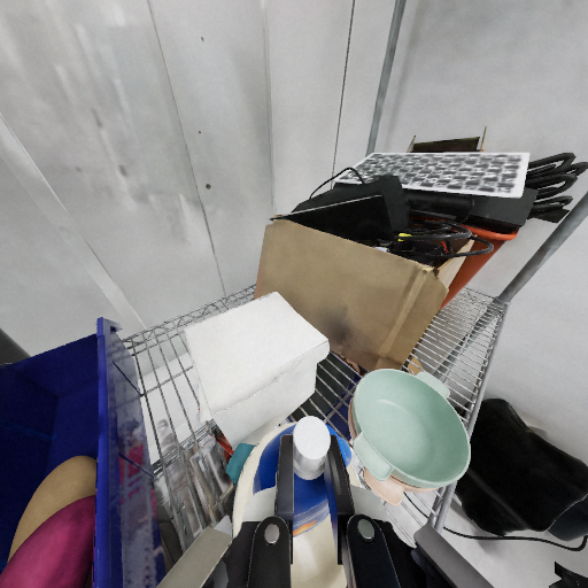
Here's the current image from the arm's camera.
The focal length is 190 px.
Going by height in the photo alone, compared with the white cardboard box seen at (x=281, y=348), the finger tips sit lower.
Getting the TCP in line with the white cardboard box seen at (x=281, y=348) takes 0.023 m to the left and 0.017 m up.
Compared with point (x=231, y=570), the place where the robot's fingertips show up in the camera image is higher.
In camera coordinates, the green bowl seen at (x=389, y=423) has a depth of 0.256 m.
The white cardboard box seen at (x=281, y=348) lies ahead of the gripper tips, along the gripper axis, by 0.117 m.
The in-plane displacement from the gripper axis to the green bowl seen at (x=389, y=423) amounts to 0.124 m to the right and 0.098 m down.
